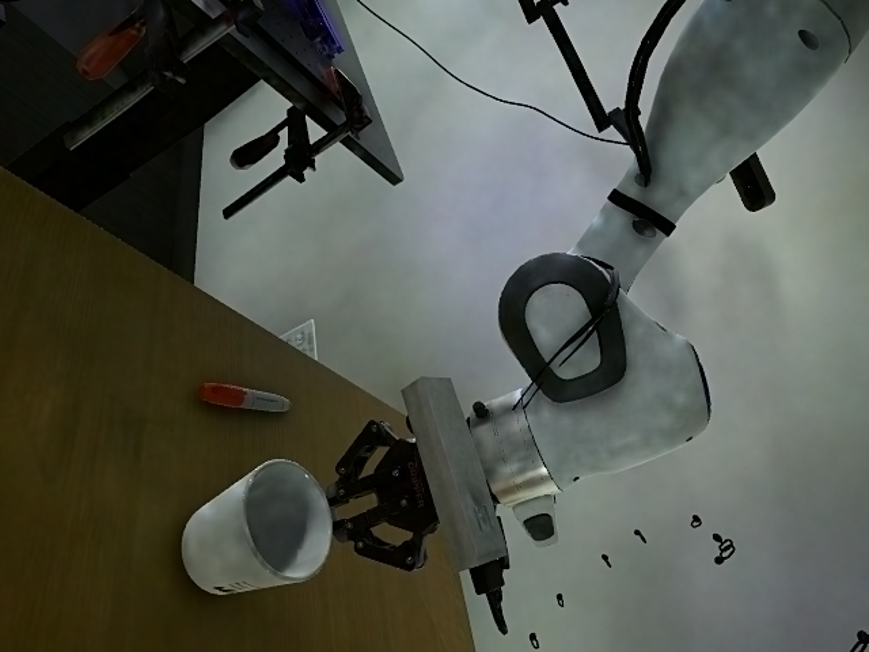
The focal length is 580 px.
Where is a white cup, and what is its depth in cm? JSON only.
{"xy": [222, 552], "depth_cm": 43.4}
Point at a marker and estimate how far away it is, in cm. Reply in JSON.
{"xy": [255, 400], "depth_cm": 62.5}
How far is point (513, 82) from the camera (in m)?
1.363
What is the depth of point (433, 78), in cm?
153.0
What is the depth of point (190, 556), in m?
0.455
